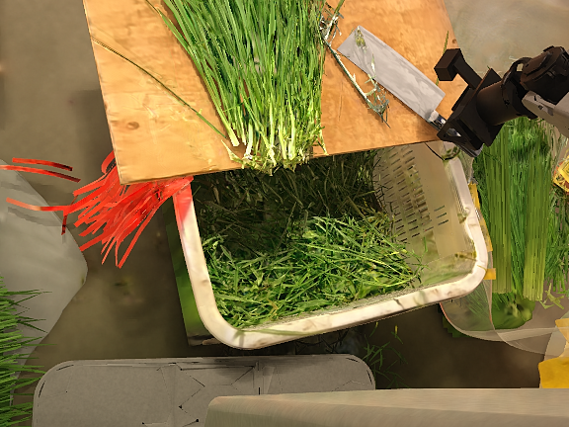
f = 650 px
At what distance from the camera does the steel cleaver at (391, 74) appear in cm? It's about 104.7 centimetres away.
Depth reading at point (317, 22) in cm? I'd estimate 100.0 centimetres.
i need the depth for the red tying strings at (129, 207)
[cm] I'd estimate 94.2 centimetres.
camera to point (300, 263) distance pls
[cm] Around 116.7 centimetres.
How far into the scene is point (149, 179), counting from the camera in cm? Around 88.9 centimetres.
